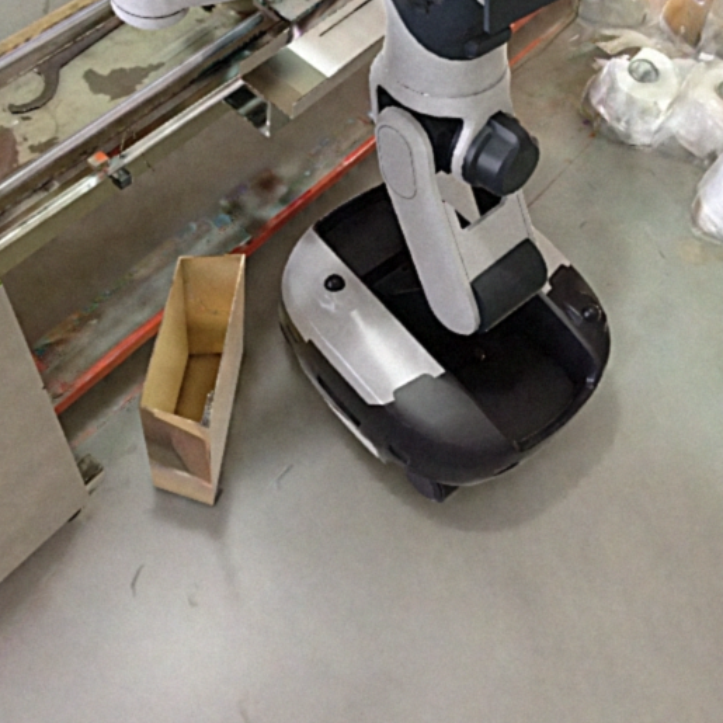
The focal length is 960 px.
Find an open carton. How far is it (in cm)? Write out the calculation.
Pixel: (215, 313)
Edge pixels: (168, 491), (213, 255)
Apparent span = √((213 - 168)² + (491 - 255)²) = 240 px
Real span ≈ 54.1 cm
Depth = focal length × real span / apparent span = 960 × 54.1 / 240 = 216.4 cm
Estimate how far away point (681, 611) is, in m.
2.20
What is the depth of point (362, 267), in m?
2.29
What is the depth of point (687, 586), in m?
2.23
